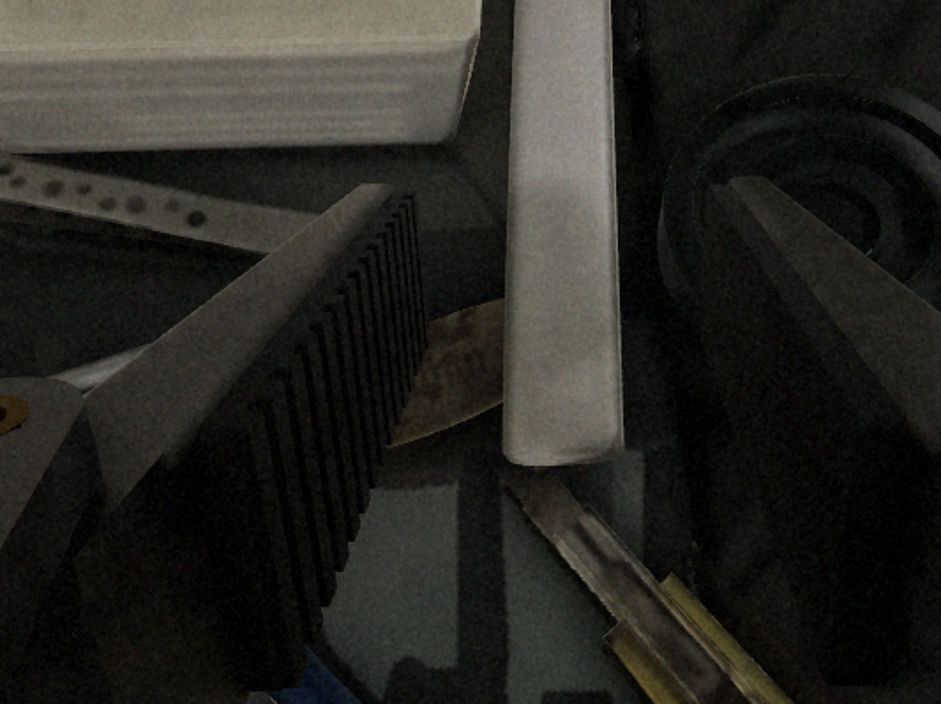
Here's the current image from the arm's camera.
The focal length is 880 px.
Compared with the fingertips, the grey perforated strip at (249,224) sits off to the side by 60 mm left.
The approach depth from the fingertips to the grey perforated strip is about 56 mm.
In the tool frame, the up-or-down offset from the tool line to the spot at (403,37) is 24 mm up.
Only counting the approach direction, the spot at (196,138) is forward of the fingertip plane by 70 mm.
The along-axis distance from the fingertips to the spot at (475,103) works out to 83 mm.
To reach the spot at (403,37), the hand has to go left.
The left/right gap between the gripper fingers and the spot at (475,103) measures 19 mm left.
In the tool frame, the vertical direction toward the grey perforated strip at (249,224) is down.
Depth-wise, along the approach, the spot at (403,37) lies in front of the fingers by 53 mm.
